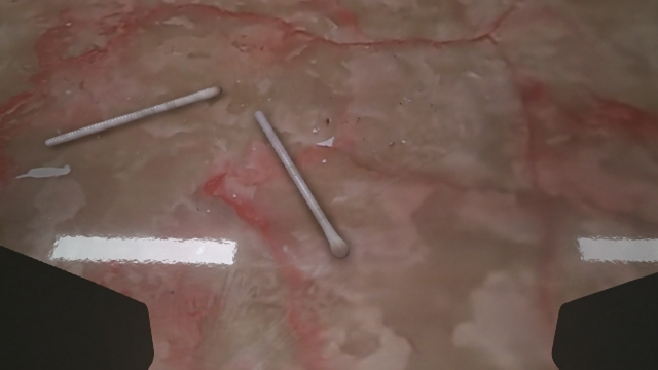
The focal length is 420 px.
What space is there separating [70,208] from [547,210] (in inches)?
14.95

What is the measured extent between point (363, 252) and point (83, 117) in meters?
0.279

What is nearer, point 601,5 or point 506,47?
point 506,47

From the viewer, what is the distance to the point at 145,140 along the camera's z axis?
1.205ft

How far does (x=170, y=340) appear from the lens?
283 millimetres

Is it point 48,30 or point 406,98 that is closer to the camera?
point 406,98

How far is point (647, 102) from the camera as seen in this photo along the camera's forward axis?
39.4cm

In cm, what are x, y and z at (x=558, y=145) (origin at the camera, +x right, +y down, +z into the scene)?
(20.1, -3.5, 36.8)

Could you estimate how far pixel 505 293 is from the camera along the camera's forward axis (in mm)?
301

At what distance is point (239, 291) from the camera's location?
30.1 cm

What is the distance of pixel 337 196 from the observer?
34.0cm

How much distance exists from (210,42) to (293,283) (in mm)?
269

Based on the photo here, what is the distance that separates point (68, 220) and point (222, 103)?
0.160 metres

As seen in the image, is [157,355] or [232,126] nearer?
[157,355]

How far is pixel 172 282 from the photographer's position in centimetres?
30.4

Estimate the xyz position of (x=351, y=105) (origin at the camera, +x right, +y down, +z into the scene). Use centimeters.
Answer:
(2.0, -7.4, 38.9)

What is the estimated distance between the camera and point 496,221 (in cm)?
33.0

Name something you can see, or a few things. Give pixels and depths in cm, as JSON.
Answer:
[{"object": "white makeup brush", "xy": [335, 242], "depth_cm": 31.2}]
